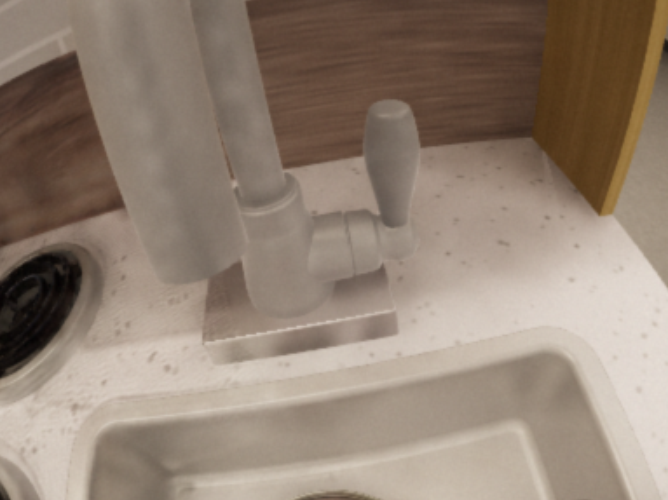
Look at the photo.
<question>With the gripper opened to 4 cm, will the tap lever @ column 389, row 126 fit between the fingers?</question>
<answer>Yes</answer>
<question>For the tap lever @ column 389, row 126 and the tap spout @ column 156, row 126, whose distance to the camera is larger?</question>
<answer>The tap lever</answer>
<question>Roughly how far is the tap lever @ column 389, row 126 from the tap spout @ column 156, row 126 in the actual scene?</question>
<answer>10.3 cm</answer>
